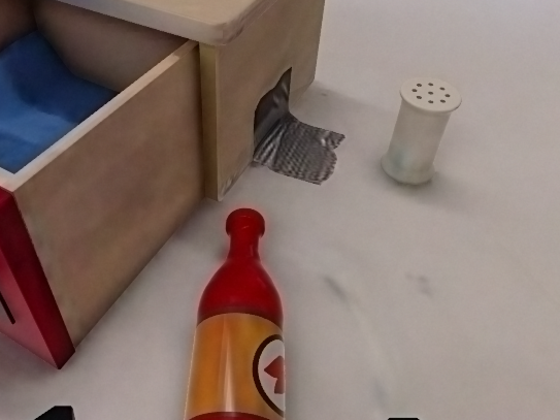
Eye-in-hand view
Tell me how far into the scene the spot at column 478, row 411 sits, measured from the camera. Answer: 20.5 cm
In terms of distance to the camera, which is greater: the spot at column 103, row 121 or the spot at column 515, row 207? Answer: the spot at column 515, row 207
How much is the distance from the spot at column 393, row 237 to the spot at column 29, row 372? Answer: 17.0 cm
